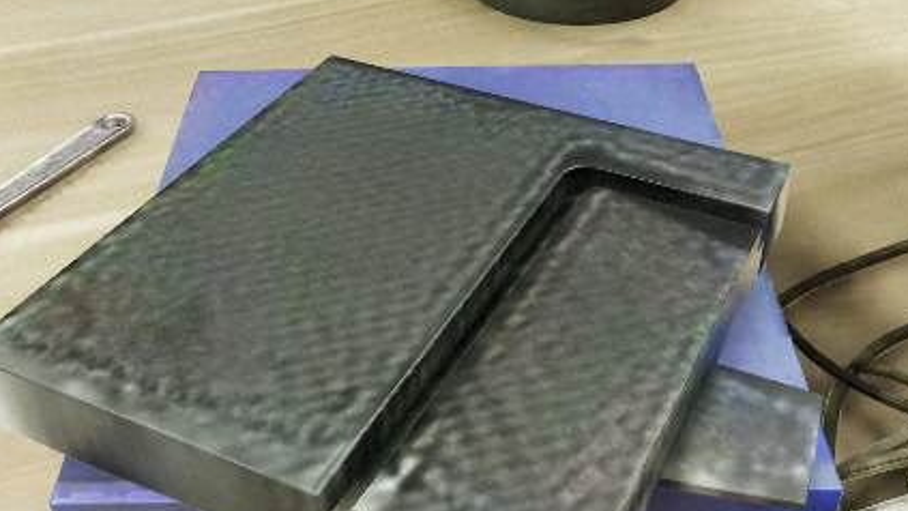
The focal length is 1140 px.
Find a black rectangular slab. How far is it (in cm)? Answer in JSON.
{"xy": [481, 355], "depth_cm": 24.7}
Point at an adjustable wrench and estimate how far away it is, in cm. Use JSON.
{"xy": [95, 140], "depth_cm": 50.1}
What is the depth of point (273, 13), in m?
0.612
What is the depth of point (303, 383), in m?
0.241
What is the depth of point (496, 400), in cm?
23.6
